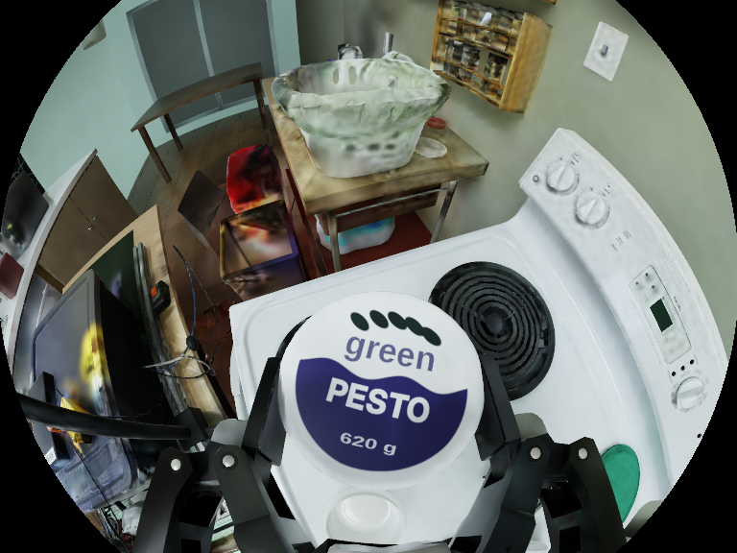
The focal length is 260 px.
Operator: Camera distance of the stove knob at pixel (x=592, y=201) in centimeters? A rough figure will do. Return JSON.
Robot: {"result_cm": 26}
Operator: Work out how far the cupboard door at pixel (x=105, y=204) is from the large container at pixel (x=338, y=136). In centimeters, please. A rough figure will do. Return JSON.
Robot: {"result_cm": 171}
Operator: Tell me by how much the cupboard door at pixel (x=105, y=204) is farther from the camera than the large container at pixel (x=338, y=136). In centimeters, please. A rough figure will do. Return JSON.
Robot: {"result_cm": 53}
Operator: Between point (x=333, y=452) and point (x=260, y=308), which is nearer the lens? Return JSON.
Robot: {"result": "point (x=333, y=452)"}
